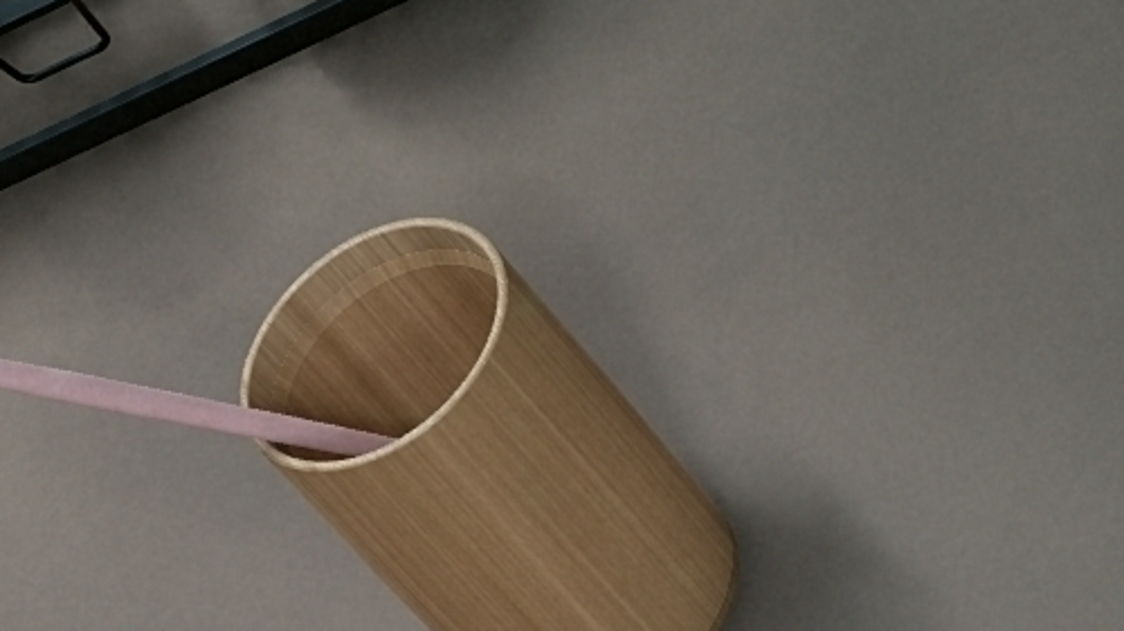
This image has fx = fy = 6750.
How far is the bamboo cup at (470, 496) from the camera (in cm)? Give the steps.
Real size ≈ 7.9 cm
Endpoints: (382, 579), (604, 372)
Size in the image = √((604 − 382)² + (579 − 372)²) = 304 px
Depth = focal length × real size / size in the image = 6750 × 7.9 / 304 = 175.4 cm
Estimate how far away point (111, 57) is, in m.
2.078
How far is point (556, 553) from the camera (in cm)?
174.7
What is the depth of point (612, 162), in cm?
192.5
